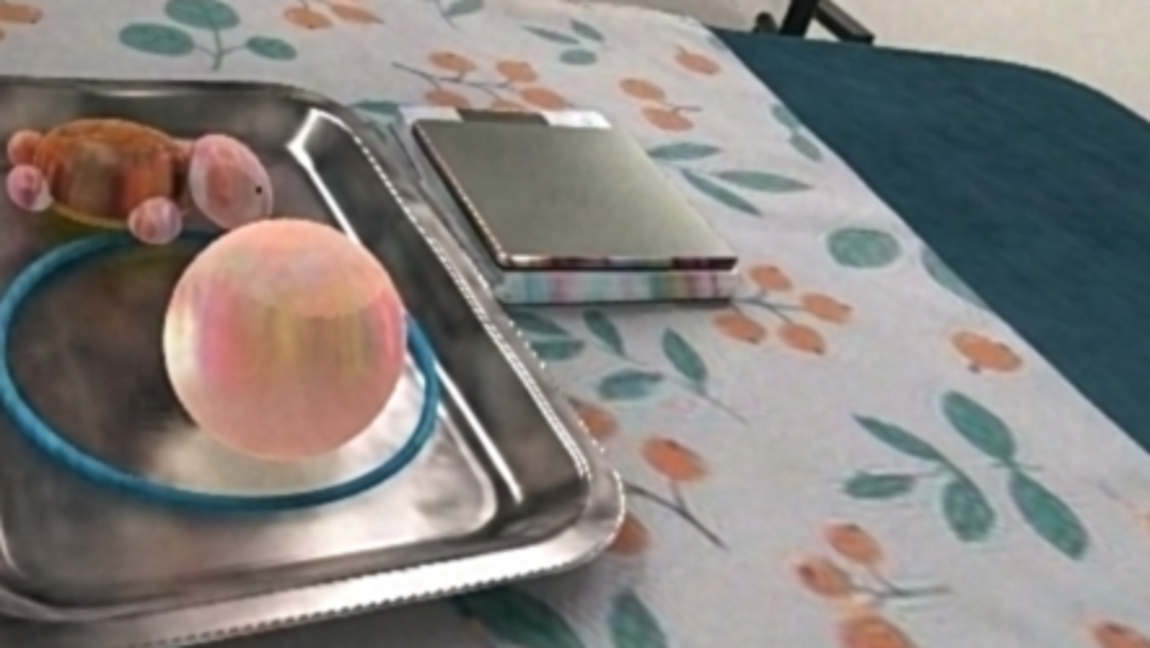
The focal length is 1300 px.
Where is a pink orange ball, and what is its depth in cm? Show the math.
Pixel: (265, 309)
Endpoints: (163, 340), (405, 340)
Size in the image = 405 - 163 = 242 px
Physical size ≈ 6.1 cm
Depth = focal length · physical size / size in the image = 1300 · 6.1 / 242 = 32.8 cm
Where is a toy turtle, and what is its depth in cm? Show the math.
Pixel: (239, 193)
Endpoints: (13, 163), (271, 201)
Size in the image = √((271 - 13)² + (201 - 163)²) = 261 px
Physical size ≈ 8.7 cm
Depth = focal length · physical size / size in the image = 1300 · 8.7 / 261 = 43.3 cm
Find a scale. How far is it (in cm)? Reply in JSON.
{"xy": [560, 229], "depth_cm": 46.6}
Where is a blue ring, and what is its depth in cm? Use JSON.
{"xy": [387, 467], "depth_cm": 35.7}
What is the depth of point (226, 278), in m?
0.319
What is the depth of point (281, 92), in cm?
49.6
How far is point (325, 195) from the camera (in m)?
0.471
